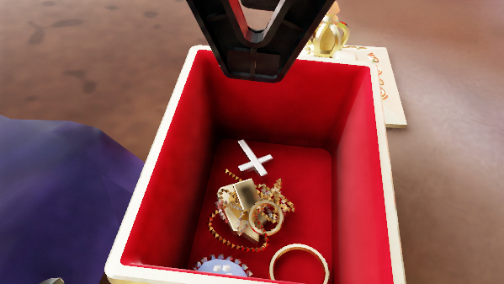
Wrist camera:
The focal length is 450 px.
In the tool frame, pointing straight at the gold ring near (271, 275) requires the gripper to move down.
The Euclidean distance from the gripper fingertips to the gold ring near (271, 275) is 4 cm.
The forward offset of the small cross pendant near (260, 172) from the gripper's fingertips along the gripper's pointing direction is 7 cm.
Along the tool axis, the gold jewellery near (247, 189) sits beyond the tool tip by 6 cm.
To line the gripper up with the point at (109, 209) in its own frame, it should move 5 cm to the left and 1 cm down.
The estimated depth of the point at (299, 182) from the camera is 16 cm.
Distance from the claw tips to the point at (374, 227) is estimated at 4 cm.
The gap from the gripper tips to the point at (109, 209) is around 8 cm.
